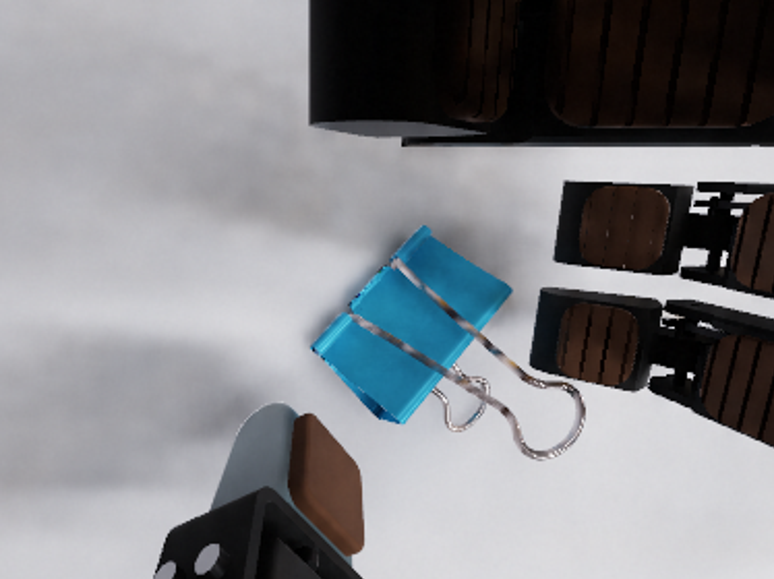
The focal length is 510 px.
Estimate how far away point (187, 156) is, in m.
0.106
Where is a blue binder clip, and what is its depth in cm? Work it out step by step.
Location: (408, 354)
Edge pixels: (367, 283), (557, 456)
Size in pixels = sqrt((557 - 367)^2 + (456 - 283)^2) = 257 px
Real size ≈ 5.4 cm
Distance from the camera = focal length * real size / size in pixels = 510 * 5.4 / 257 = 10.7 cm
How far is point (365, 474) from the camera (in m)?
0.133
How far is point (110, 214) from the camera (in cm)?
10.1
